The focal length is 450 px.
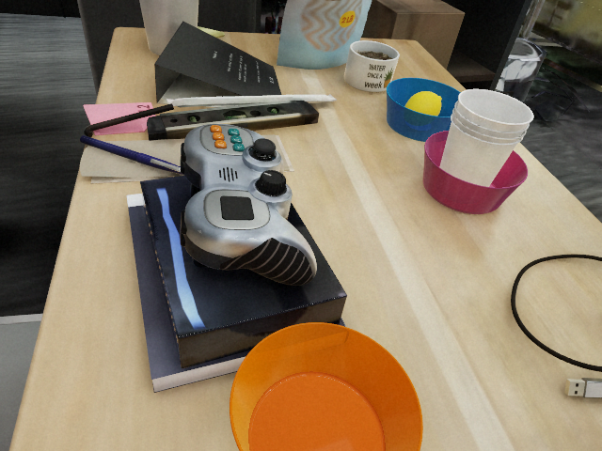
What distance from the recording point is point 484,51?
1624 millimetres

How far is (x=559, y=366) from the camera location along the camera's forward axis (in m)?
0.38

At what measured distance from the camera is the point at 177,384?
0.33 metres

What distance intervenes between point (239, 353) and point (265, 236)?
9.6 centimetres

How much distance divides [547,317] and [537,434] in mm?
123

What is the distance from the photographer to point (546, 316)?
42.0cm

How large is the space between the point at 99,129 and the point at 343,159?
304mm

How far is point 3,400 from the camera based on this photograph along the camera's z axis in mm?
1257

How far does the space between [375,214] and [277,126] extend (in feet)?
0.66

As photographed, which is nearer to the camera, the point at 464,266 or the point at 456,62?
the point at 464,266

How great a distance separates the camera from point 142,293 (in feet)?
1.19

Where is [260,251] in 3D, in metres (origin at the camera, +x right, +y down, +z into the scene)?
(-0.027, 0.017, 0.299)

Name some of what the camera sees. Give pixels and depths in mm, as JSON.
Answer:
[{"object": "flat brown rectangle", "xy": [102, 169], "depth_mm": 493}, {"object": "black cable", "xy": [576, 364], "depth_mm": 344}, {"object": "silver game controller", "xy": [250, 178], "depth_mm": 342}, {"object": "black spirit level", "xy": [171, 130], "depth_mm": 555}]

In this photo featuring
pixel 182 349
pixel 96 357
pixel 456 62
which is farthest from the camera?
pixel 456 62

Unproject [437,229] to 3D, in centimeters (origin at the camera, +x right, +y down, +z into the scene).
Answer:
(14.9, 0.5, 49.5)

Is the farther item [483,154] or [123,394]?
[483,154]

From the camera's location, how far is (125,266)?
15.97 inches

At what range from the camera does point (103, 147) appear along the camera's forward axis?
52.1 centimetres
